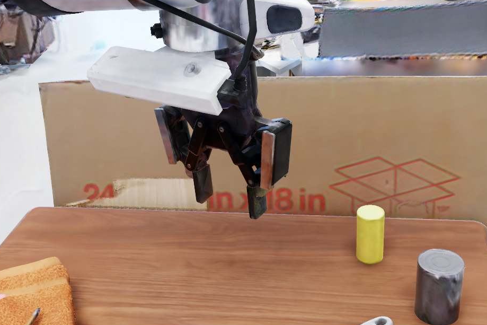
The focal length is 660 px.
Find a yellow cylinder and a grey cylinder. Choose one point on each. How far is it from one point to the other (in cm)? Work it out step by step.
Yellow cylinder: at (370, 255), depth ≈ 73.6 cm
Grey cylinder: at (428, 304), depth ≈ 63.9 cm
Difference across the image ≈ 4.8 cm
Depth difference = 73.6 − 63.9 = 9.7 cm
Straight-line distance = √(difference across the image² + depth difference²) = √(4.8² + 9.7²) = 10.8 cm
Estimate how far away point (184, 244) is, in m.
0.811
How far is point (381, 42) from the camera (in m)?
1.532
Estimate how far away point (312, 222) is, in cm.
82.7
